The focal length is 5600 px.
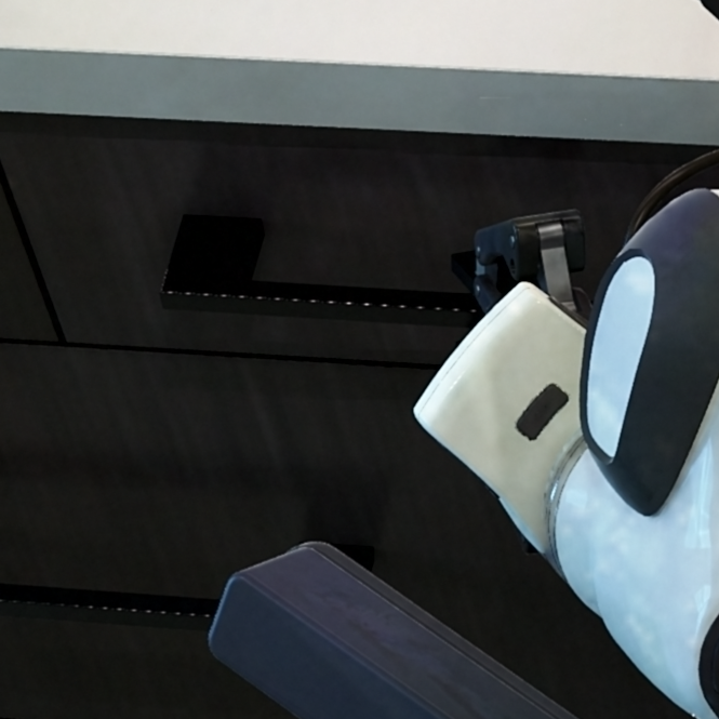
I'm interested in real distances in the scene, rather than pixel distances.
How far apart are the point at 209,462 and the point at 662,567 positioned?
20.33 inches

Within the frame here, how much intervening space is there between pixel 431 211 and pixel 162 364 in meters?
0.177

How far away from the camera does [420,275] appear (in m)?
2.237

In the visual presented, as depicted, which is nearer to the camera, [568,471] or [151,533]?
[568,471]

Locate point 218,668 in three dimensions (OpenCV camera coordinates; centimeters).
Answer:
(-6.3, 13.8, 251.0)

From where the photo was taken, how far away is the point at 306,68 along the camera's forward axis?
2.125 m

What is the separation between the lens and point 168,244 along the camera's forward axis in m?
2.257

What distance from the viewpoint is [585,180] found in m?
2.164

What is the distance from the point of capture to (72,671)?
2.539 meters

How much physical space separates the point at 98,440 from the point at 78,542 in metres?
0.083

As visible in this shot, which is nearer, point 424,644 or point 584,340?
point 424,644

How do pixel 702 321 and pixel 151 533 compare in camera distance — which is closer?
pixel 702 321

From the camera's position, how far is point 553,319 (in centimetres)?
197.4

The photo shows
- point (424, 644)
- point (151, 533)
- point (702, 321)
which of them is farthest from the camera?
point (151, 533)

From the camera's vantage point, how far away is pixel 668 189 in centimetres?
201.8

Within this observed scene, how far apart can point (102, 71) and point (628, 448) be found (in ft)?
1.163

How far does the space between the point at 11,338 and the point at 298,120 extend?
235 millimetres

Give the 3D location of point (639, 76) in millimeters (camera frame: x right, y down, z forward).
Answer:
(104, -106, 2087)

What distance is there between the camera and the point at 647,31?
6.890ft

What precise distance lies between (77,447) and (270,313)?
0.207 meters

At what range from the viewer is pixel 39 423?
2.381m

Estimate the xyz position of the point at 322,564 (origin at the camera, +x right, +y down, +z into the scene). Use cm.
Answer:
(-1.0, 5.8, 159.6)

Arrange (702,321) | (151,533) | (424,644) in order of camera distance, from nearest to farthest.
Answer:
(424,644) → (702,321) → (151,533)
